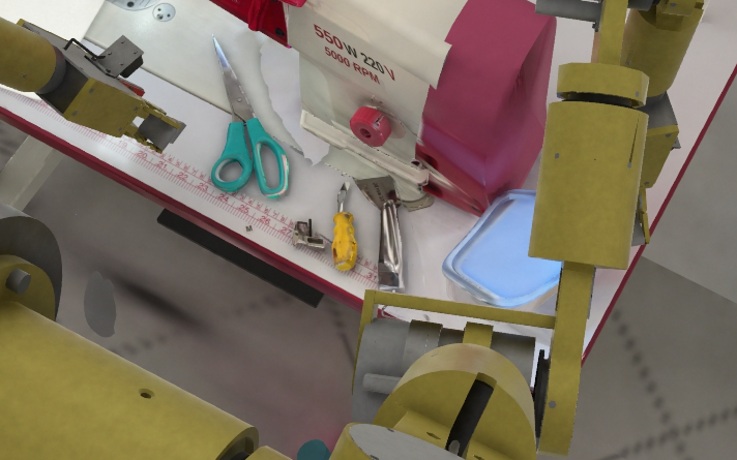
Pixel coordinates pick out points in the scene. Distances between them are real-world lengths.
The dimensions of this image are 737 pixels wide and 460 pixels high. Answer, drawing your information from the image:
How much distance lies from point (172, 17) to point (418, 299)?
687 mm

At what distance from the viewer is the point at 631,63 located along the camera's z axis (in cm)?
90.4

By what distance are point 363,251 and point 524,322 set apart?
1.561ft

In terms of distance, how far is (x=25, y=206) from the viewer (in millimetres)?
2079

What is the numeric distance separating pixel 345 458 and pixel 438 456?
0.06 meters

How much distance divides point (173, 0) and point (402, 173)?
0.37 meters

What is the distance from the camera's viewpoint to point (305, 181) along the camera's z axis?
4.296 ft

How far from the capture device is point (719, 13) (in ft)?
4.60

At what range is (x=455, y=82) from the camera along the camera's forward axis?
1103mm

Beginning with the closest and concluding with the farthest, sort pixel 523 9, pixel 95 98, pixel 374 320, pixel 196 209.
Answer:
pixel 374 320
pixel 95 98
pixel 523 9
pixel 196 209

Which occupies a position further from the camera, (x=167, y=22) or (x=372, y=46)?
(x=167, y=22)

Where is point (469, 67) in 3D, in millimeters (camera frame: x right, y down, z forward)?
(88, -142, 1090)

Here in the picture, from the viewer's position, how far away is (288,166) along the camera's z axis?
1.30 metres

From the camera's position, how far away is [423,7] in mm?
1107

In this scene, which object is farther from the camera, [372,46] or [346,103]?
[346,103]

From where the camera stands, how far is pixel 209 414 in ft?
1.70

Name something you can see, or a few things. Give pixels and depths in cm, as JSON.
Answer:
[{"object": "teal handled scissors", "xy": [237, 150], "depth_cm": 131.3}, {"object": "cream reverse lever", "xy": [376, 157], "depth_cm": 124.1}, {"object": "yellow stubby screwdriver", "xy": [341, 241], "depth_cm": 125.2}, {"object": "red dial", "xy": [371, 132], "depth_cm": 120.1}]

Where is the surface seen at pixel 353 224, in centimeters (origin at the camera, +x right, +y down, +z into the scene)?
(-1.5, -0.5, 128.8)
